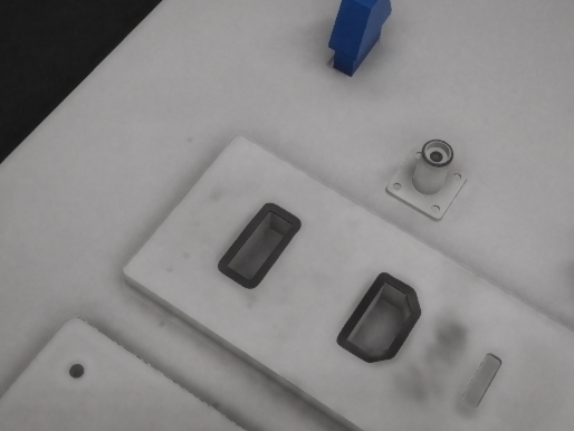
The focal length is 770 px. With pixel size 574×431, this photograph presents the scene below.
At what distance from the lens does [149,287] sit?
193 mm

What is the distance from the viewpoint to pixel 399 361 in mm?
185

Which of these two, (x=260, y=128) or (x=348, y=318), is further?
(x=260, y=128)

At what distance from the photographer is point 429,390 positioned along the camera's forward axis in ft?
0.596

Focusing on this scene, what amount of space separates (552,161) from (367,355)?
8.4 centimetres

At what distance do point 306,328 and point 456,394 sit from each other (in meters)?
0.039

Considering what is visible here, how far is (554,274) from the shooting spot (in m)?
0.205

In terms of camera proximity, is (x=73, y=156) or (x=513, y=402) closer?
(x=513, y=402)

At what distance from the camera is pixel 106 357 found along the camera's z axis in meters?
0.184

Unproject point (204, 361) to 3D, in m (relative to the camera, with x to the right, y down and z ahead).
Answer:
(-0.020, 0.036, 0.193)

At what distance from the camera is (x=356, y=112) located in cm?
22.8

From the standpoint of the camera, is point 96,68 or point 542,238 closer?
point 542,238

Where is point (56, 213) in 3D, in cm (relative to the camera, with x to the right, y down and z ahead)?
(-6.2, 0.0, 21.1)

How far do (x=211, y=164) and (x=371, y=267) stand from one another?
51mm

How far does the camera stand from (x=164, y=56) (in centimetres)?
23.6

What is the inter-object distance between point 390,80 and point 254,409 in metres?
0.106

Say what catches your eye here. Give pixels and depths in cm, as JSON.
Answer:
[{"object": "blue block", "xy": [359, 16], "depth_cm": 21.5}]

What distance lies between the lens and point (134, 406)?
0.586 feet
